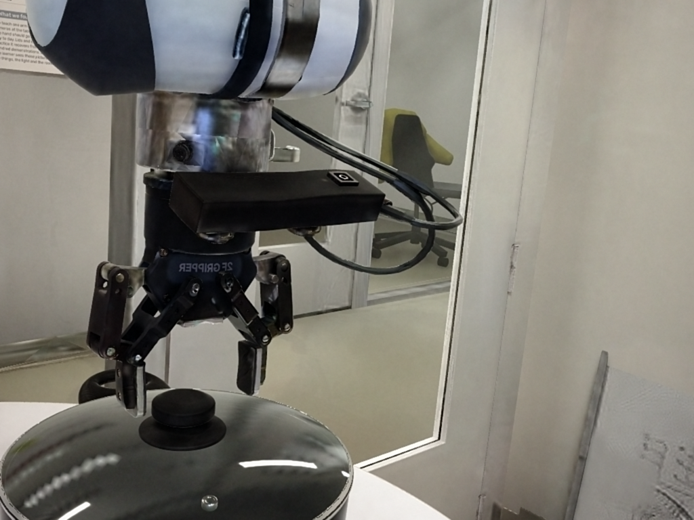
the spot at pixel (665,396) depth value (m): 1.82
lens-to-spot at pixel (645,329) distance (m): 1.84
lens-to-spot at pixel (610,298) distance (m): 1.90
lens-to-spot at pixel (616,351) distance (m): 1.90
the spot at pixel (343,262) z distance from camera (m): 0.65
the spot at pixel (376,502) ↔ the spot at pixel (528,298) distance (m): 1.30
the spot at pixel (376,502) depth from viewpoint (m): 0.81
